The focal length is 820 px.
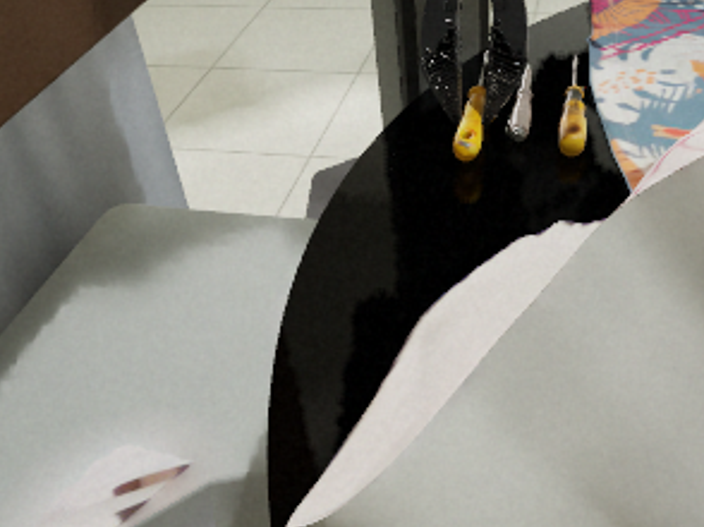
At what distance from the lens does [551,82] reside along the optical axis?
0.68 m

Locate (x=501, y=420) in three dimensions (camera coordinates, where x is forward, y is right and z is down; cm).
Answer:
(34.9, 6.6, 6.8)

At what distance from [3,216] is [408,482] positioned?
66.2cm

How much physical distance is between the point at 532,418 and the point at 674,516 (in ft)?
0.23

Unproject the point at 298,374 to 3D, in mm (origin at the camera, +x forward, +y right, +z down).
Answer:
(448, -28, 62)

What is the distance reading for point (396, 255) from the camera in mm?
522

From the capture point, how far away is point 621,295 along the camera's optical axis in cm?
32.8

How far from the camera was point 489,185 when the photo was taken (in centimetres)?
57.2

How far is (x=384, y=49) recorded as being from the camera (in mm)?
1210

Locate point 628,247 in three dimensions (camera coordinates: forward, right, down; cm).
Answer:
(32.6, 11.2, -0.6)

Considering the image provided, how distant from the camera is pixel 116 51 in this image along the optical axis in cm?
104.1

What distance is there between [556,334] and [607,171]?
0.27m

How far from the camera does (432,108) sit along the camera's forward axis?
0.67 metres

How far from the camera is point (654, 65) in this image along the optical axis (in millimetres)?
679

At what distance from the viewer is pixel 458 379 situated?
14.91 inches
